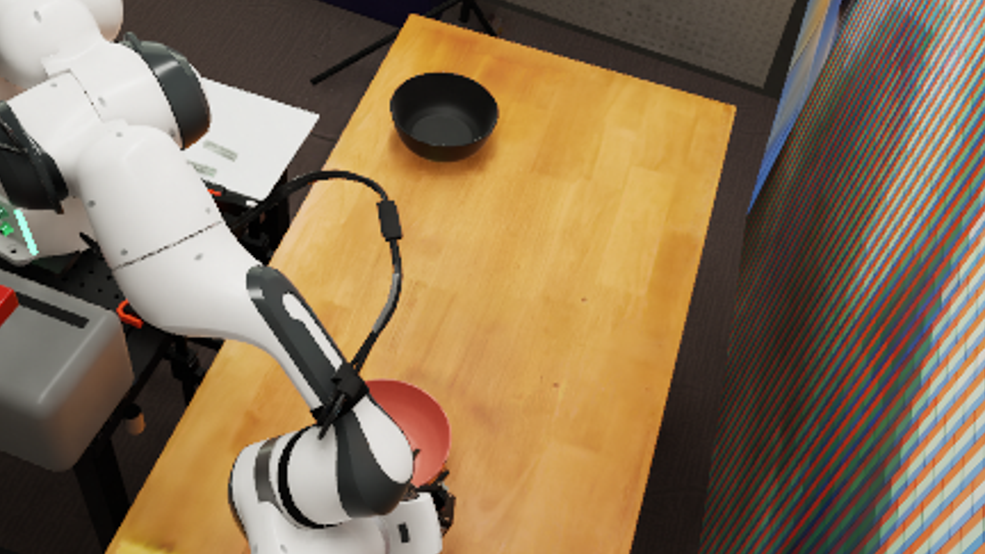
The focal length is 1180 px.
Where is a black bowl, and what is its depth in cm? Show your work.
Pixel: (432, 110)
Edge pixels: (392, 117), (498, 117)
Size in pixels = 498 - 392 = 106 px
True size: about 16.7 cm
Depth = focal length * true size / size in pixels = 1180 * 16.7 / 106 = 185.9 cm
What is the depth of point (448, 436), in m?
1.481
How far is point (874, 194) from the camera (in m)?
1.793
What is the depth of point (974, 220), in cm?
131.0
